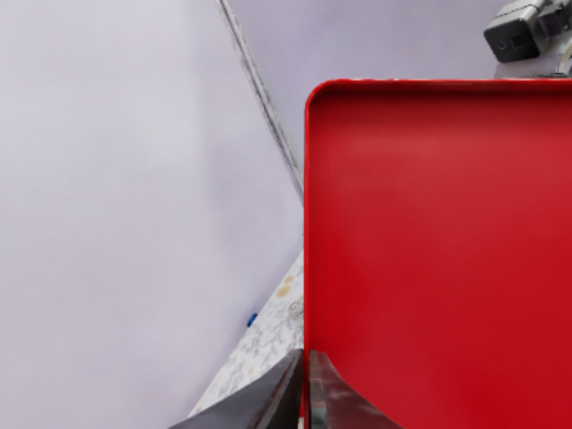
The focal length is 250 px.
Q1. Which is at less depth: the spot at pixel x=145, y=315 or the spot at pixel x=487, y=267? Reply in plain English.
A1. Comparing the spot at pixel x=145, y=315 with the spot at pixel x=487, y=267, the nearer to the camera is the spot at pixel x=487, y=267.

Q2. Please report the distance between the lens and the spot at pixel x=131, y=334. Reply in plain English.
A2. Looking through the camera, the spot at pixel x=131, y=334 is about 412 mm away.

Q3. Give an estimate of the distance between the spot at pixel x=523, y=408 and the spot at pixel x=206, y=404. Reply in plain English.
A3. Measured point to point, the spot at pixel x=523, y=408 and the spot at pixel x=206, y=404 are 484 mm apart.

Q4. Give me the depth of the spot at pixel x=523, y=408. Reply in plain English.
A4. Along the camera's viewing axis, the spot at pixel x=523, y=408 is 95 mm out.

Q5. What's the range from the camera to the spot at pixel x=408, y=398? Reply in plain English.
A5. Along the camera's viewing axis, the spot at pixel x=408, y=398 is 102 mm out.

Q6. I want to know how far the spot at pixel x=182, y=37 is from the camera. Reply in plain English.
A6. Seen from the camera, the spot at pixel x=182, y=37 lies at a depth of 552 mm.

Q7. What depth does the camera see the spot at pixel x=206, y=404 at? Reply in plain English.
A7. Relative to the camera, the spot at pixel x=206, y=404 sits at a depth of 447 mm.

